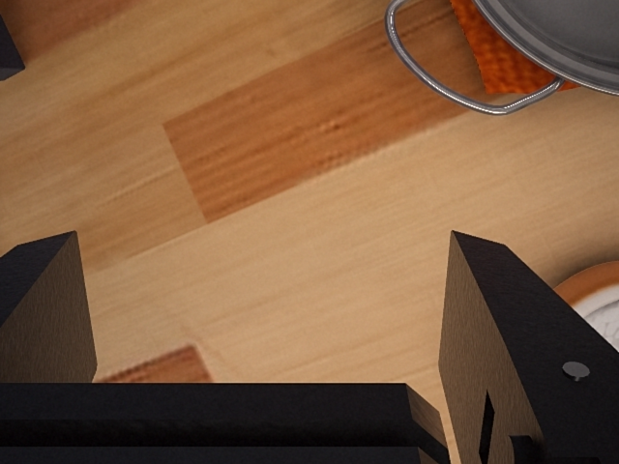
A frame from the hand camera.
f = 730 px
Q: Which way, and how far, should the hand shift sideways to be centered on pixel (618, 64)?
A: Right by 85 mm
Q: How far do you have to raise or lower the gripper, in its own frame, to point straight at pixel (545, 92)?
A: Up by 16 mm
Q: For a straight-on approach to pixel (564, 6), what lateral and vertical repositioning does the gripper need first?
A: Right by 71 mm, up by 31 mm
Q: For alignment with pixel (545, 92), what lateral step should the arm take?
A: Right by 60 mm
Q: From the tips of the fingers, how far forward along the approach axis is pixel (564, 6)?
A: Roughly 94 mm
